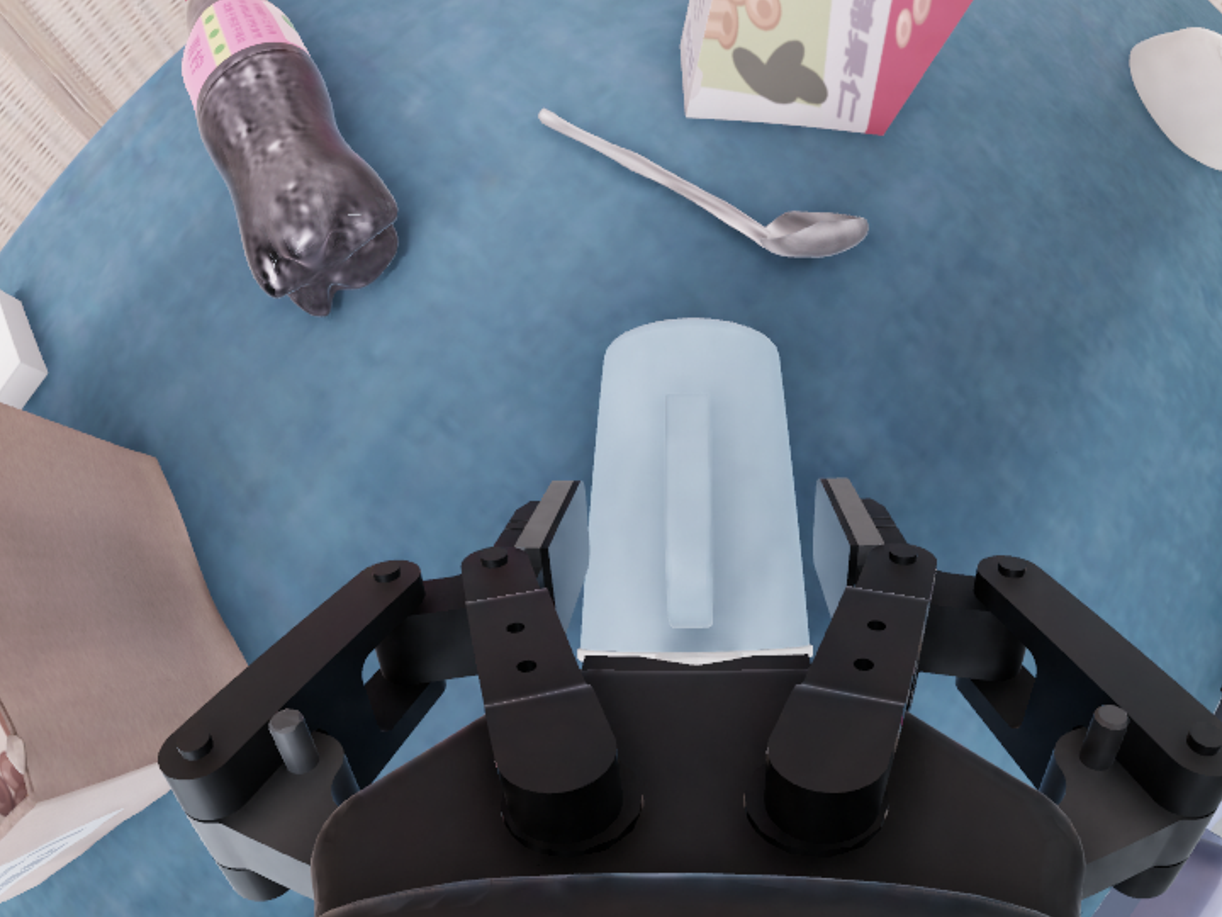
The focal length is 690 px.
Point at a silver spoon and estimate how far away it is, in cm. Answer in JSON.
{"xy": [807, 231], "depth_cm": 27.4}
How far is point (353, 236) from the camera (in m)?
0.235
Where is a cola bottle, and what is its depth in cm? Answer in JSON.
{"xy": [294, 157], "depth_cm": 21.4}
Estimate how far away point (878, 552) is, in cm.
11.6
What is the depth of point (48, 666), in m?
0.125
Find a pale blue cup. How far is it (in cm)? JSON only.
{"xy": [705, 581], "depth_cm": 17.7}
